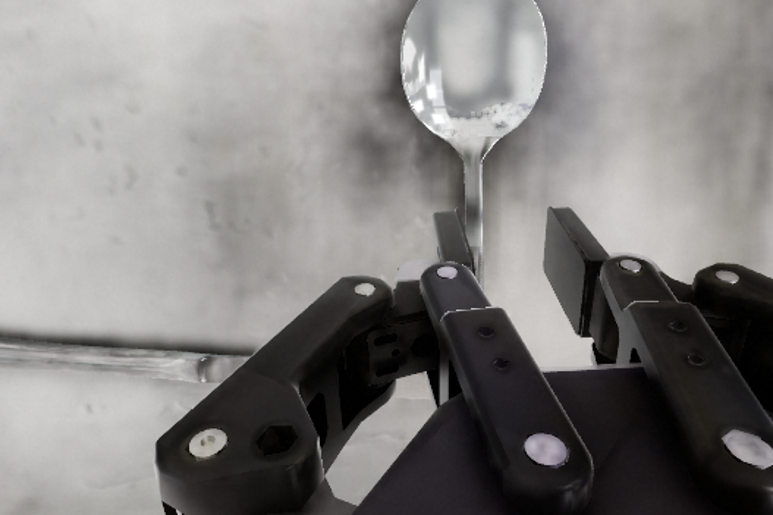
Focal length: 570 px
What's the approach distance from the fingertips to the silver spoon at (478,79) in meters? A rough figure will do. Reply in plain English.
That'd be 0.02 m.
tcp to the spot at (81,229) along the approach axis, how far
Use meters. A rough figure will do. Reply in plain English.
Still 0.03 m.
With depth held fixed, what translation aligns the gripper with the silver spoon in meters? A rough figure will do. Reply in plain English.
The move is 0.01 m to the left and 0.04 m up.
How far do I need to slide sideways to line up with the spot at (81,229) in meters? A rough figure will do. Reply in plain English.
0.14 m to the left.
